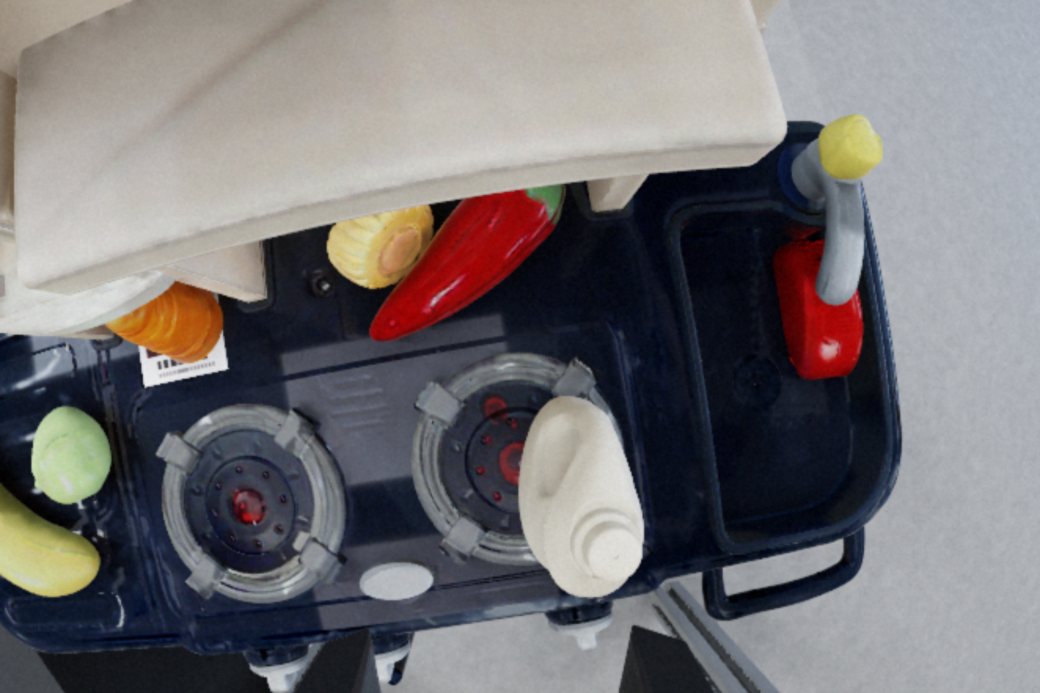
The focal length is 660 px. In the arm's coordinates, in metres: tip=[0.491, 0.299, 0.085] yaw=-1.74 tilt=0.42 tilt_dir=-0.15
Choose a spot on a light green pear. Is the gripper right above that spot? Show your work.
Light green pear: at (69, 447)
Where the gripper would land: (496, 538)
Error right in the picture ≈ -0.166 m
Error up in the picture ≈ 0.037 m
Picture right, in the arm's axes = (cos(yaw), sin(yaw)) = (cos(-1.74), sin(-1.74)) = (-0.168, -0.986)
Picture up, in the arm's axes = (-sin(yaw), cos(yaw)) = (0.986, -0.168)
Move = error right × picture right + error up × picture up = -0.166 × (-0.168, -0.986) + 0.037 × (0.986, -0.168) = (0.064, 0.157) m
Target = tip + move = (0.491, 0.299) + (0.064, 0.157) = (0.555, 0.456) m
Length of the move = √(0.064² + 0.157²) = 0.170 m
Lined up (within 0.02 m)? 0.170 ≥ 0.02, so no
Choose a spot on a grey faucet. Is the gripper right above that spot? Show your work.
Grey faucet: at (855, 153)
Where the gripper would land: (496, 538)
Error right in the picture ≈ 0.123 m
Error up in the picture ≈ 0.142 m
Picture right, in the arm's axes = (cos(yaw), sin(yaw)) = (cos(-1.74), sin(-1.74)) = (-0.168, -0.986)
Picture up, in the arm's axes = (-sin(yaw), cos(yaw)) = (0.986, -0.168)
Move = error right × picture right + error up × picture up = 0.123 × (-0.168, -0.986) + 0.142 × (0.986, -0.168) = (0.119, -0.145) m
Target = tip + move = (0.491, 0.299) + (0.119, -0.145) = (0.610, 0.154) m
Length of the move = √(0.119² + (-0.145)²) = 0.188 m
Lined up (within 0.02 m)? 0.188 ≥ 0.02, so no
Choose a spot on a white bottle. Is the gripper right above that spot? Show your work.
White bottle: at (577, 517)
Where the gripper would land: (496, 538)
Error right in the picture ≈ 0.019 m
Error up in the picture ≈ 0.027 m
Picture right, in the arm's axes = (cos(yaw), sin(yaw)) = (cos(-1.74), sin(-1.74)) = (-0.168, -0.986)
Picture up, in the arm's axes = (-sin(yaw), cos(yaw)) = (0.986, -0.168)
Move = error right × picture right + error up × picture up = 0.019 × (-0.168, -0.986) + 0.027 × (0.986, -0.168) = (0.023, -0.023) m
Target = tip + move = (0.491, 0.299) + (0.023, -0.023) = (0.514, 0.276) m
Length of the move = √(0.023² + (-0.023)²) = 0.033 m
Lined up (within 0.02 m)? 0.033 ≥ 0.02, so no
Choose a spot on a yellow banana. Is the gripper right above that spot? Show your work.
Yellow banana: at (62, 563)
Where the gripper would land: (496, 538)
Error right in the picture ≈ -0.178 m
Error up in the picture ≈ -0.012 m
Picture right, in the arm's axes = (cos(yaw), sin(yaw)) = (cos(-1.74), sin(-1.74)) = (-0.168, -0.986)
Picture up, in the arm's axes = (-sin(yaw), cos(yaw)) = (0.986, -0.168)
Move = error right × picture right + error up × picture up = -0.178 × (-0.168, -0.986) + (-0.012) × (0.986, -0.168) = (0.018, 0.178) m
Target = tip + move = (0.491, 0.299) + (0.018, 0.178) = (0.509, 0.477) m
Length of the move = √(0.018² + 0.178²) = 0.179 m
Lined up (within 0.02 m)? 0.179 ≥ 0.02, so no
